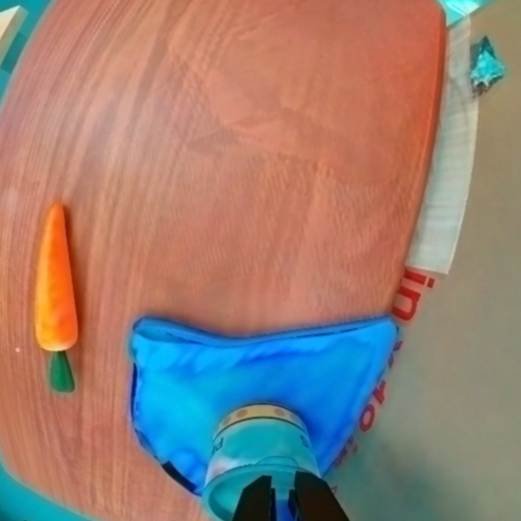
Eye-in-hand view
the orange carrot vertical displacement from fingertip boresight, wrist camera:
up: 5.2 cm
the blue folded cloth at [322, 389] lateral side relative to the gripper:
right
side offset from the jaws to the can at [267, 435]:
left: 0.3 cm
the orange carrot left-right relation to gripper:
left
